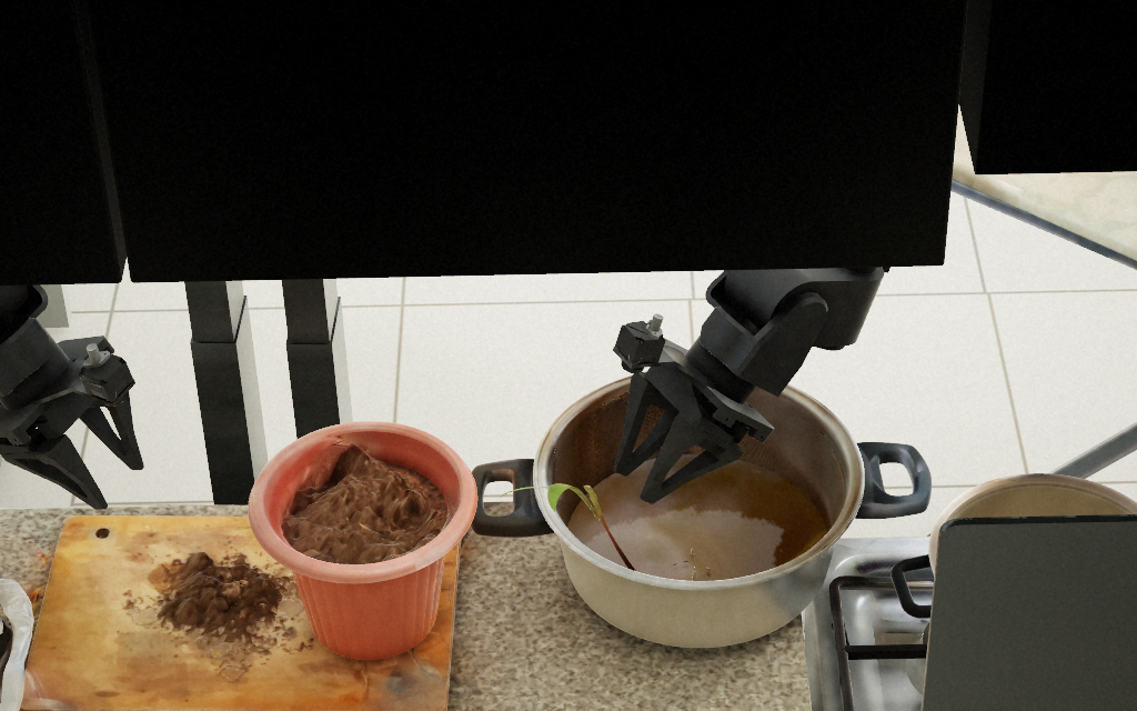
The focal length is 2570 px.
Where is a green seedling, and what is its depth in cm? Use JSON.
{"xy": [554, 489], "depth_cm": 187.4}
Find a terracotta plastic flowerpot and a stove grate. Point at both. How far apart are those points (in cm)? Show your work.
Terracotta plastic flowerpot: pixel (354, 604), depth ≈ 192.6 cm
Stove grate: pixel (862, 652), depth ≈ 198.5 cm
Difference across the image ≈ 38.9 cm
Depth difference = 198.5 - 192.6 = 5.9 cm
Total distance = √(difference across the image² + depth difference²) = √(38.9² + 5.9²) = 39.3 cm
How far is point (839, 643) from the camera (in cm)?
199.1
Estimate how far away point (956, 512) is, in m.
1.988
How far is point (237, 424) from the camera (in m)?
2.579
